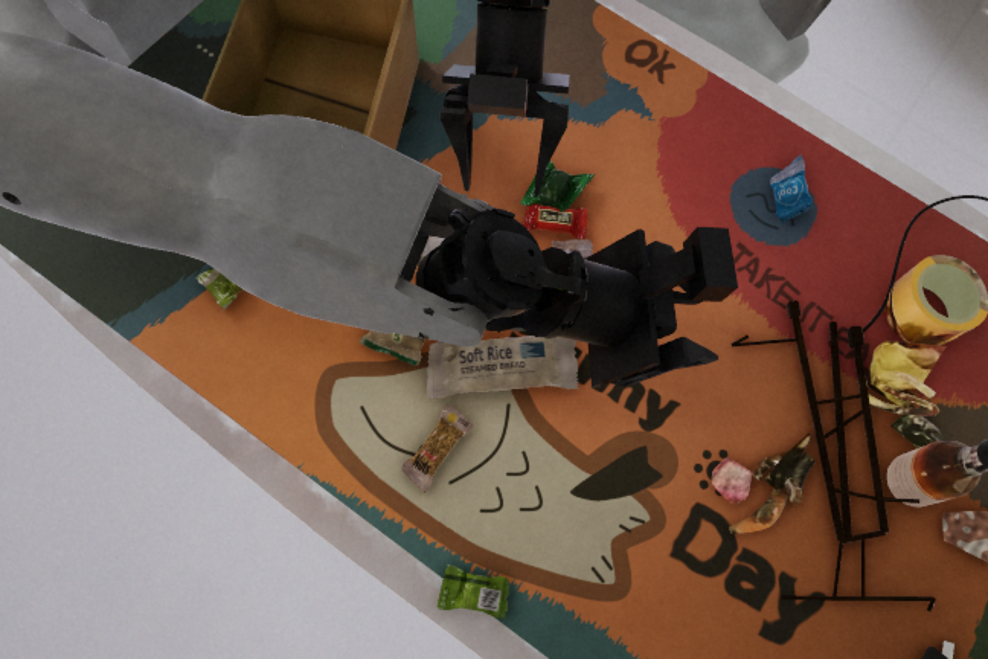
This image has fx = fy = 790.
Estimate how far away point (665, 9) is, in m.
1.332
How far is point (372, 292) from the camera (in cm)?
46.5
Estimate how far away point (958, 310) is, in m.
0.769
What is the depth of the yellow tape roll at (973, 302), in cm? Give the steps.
Real size ≈ 7.8 cm
Edges: (915, 265), (955, 338)
Size in the image = √((955 − 915)² + (338 − 265)²) = 83 px
Distance = focal length × real size ÷ size in the image = 790 × 7.8 ÷ 83 = 74.2 cm
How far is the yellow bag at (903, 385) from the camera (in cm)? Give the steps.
Real size ≈ 6.6 cm
Edges: (900, 413), (908, 343)
Size in the image = √((908 − 900)² + (413 − 343)²) = 70 px
Distance = focal length × real size ÷ size in the image = 790 × 6.6 ÷ 70 = 74.5 cm
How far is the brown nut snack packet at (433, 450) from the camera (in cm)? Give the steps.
Real size ≈ 7.3 cm
Edges: (411, 481), (461, 413)
Size in the image = √((461 − 411)² + (481 − 413)²) = 84 px
Distance = focal length × real size ÷ size in the image = 790 × 7.3 ÷ 84 = 68.7 cm
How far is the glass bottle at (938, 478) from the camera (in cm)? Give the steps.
Real size ≈ 4.6 cm
Edges: (926, 445), (946, 500)
Size in the image = √((946 − 926)² + (500 − 445)²) = 59 px
Distance = focal length × real size ÷ size in the image = 790 × 4.6 ÷ 59 = 61.6 cm
